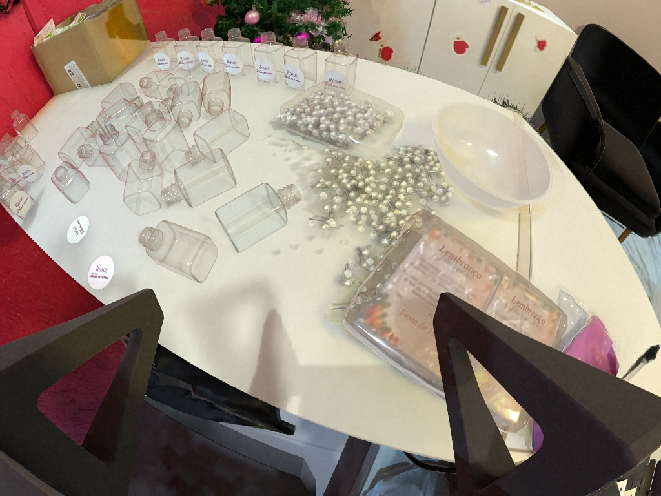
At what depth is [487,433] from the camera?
6.4cm

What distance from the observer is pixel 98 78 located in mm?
310

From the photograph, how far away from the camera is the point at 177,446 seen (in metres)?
0.566

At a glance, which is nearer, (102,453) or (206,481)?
(102,453)

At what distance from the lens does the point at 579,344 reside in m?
0.162

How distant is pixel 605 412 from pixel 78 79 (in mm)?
625

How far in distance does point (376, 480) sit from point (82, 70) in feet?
2.817

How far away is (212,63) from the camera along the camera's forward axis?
11.58 inches

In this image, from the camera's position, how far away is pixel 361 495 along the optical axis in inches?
14.91

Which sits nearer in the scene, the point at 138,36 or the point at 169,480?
the point at 138,36

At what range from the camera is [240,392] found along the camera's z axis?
0.315m

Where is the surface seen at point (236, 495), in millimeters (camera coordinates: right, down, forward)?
(-233, 614, 522)

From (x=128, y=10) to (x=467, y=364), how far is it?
1.928 ft

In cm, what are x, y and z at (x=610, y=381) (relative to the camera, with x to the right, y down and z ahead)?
(5.0, 2.4, 3.2)

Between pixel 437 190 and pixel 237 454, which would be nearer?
pixel 437 190

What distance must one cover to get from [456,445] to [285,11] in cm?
74.7

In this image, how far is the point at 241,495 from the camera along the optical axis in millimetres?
523
